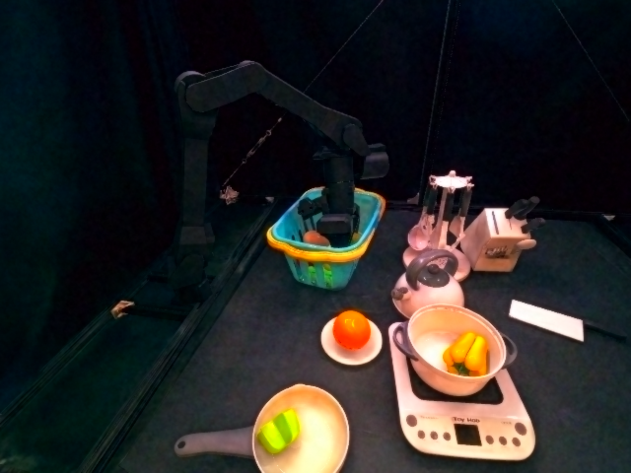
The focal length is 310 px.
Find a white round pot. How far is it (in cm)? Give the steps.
Pixel: (429, 339)
Endpoints: (418, 375), (485, 319)
Apparent size = sqrt((485 - 418)^2 + (375 - 319)^2) = 87 px
Physical size: about 12.4 cm
Depth = focal length * physical size / apparent size = 310 * 12.4 / 87 = 44.2 cm
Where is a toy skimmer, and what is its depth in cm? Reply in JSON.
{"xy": [447, 212], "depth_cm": 56.4}
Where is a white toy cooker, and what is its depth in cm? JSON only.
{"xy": [480, 424], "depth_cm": 37.1}
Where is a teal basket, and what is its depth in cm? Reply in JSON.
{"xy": [372, 213], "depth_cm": 69.5}
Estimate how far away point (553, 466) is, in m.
0.36
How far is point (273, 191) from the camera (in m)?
0.96
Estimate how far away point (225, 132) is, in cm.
88.8
